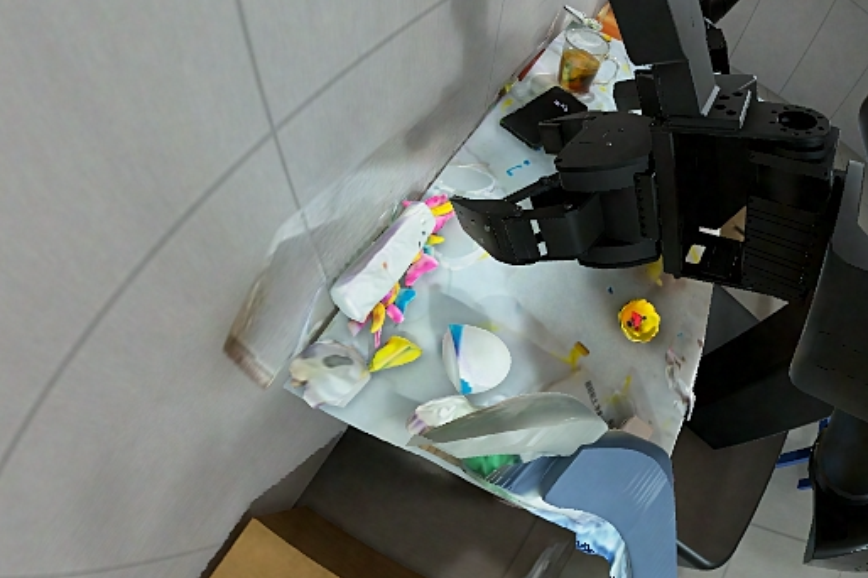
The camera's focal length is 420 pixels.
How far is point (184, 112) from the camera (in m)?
0.179
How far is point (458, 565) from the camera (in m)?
0.710
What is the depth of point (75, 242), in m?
0.146
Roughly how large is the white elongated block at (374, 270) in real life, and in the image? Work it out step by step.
Real size ~ 15.6 cm
Edge pixels: (341, 310), (428, 209)
Size in the image = sqrt((428 - 341)**2 + (310 - 209)**2) = 133 px
